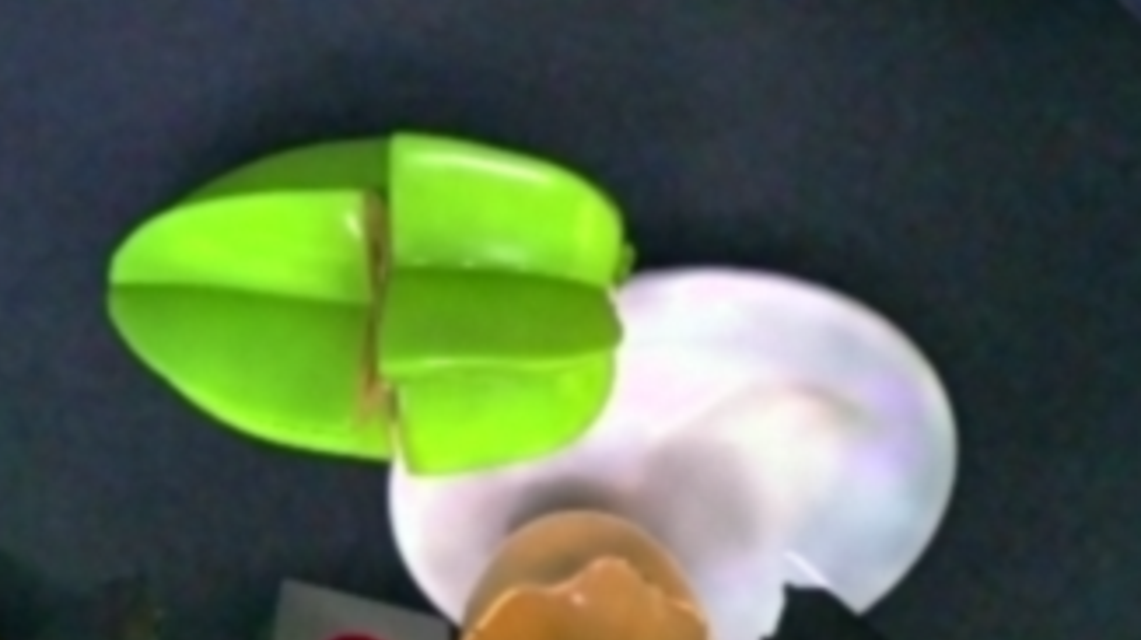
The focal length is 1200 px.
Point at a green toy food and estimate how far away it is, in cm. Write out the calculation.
Pixel: (463, 271)
Edges: (385, 302), (618, 317)
Size in the image = √((618 - 385)² + (317 - 302)²) = 233 px
Real size ≈ 3.0 cm
Depth = focal length · real size / size in the image = 1200 · 3.0 / 233 = 15.5 cm
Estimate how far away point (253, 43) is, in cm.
17.6
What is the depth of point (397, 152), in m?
0.15
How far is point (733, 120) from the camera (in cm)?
18.2
